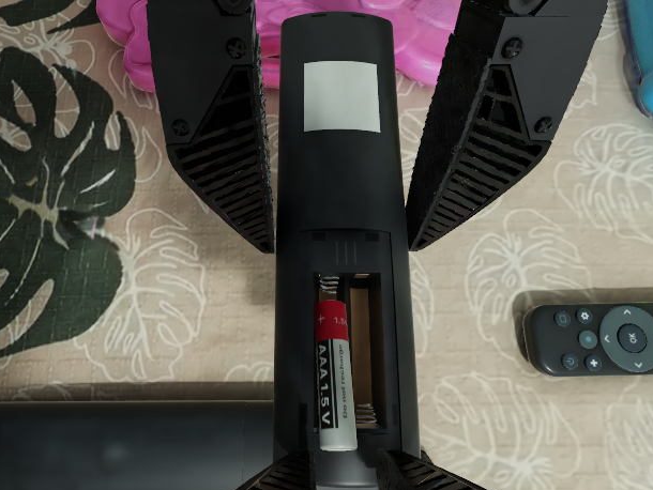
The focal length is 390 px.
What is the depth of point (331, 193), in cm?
13.4
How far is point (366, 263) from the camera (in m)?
0.129
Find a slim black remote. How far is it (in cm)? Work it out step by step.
Position in the image: (587, 328)
Edges: (610, 302), (612, 375)
Apparent size = √((612 − 610)² + (375 − 302)²) = 73 px
Real size ≈ 3.8 cm
Depth = focal length × real size / apparent size = 390 × 3.8 / 73 = 20.3 cm
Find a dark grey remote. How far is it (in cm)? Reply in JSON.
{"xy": [10, 454], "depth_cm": 18.1}
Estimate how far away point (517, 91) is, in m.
0.099
